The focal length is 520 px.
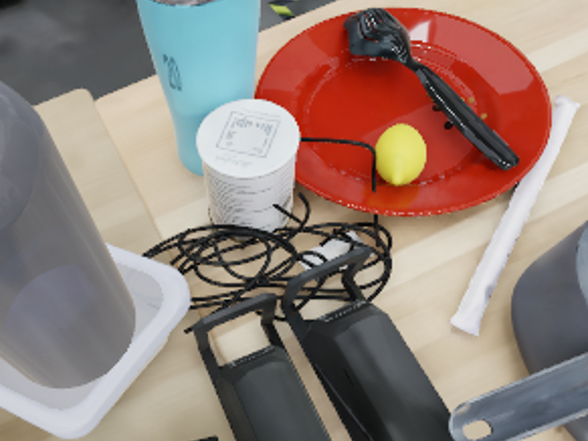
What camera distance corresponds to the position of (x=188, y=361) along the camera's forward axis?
0.385 metres

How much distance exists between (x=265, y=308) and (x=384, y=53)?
0.291m

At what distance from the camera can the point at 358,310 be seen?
0.358 metres

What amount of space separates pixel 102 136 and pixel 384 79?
0.288 meters

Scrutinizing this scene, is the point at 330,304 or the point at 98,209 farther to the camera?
the point at 98,209

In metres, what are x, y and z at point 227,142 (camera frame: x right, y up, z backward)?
(-0.056, 0.055, -0.400)

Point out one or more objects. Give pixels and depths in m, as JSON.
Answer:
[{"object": "grey dustpan", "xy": [584, 369], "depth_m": 0.335}]

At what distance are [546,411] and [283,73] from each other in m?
0.376

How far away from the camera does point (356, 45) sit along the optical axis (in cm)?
54.9

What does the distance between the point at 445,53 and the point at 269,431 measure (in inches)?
16.63

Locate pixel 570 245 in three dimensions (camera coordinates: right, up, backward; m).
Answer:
(0.177, -0.022, -0.384)

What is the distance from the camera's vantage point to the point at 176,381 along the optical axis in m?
0.374

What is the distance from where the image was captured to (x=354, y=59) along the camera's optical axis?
57.9 cm

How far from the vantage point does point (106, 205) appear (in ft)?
1.537

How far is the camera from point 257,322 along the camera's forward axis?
40.7 centimetres

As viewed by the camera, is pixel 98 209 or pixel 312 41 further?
pixel 312 41

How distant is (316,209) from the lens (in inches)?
18.70
